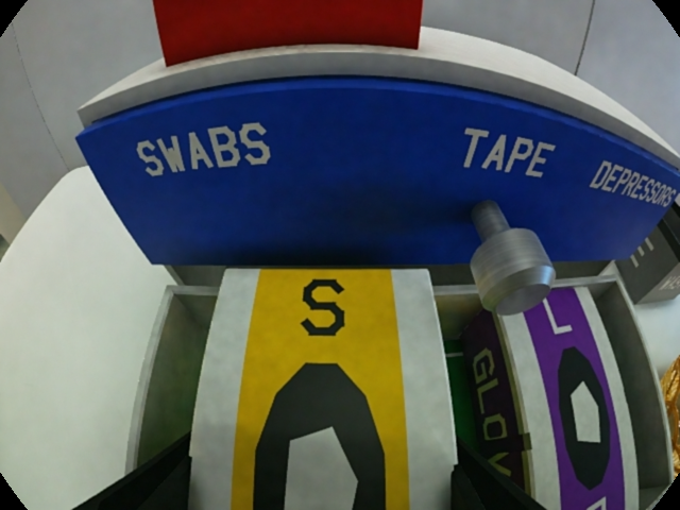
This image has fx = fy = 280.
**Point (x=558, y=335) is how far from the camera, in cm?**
Looks like 9.2 cm.

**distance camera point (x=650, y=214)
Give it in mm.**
Looks like 74 mm.

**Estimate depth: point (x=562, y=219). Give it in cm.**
Somewhere near 8.2 cm.

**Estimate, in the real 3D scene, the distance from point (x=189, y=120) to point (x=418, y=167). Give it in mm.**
Approximately 60 mm.

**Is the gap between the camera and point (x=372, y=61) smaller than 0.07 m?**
yes

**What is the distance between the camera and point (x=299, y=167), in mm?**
It's 69 mm away.

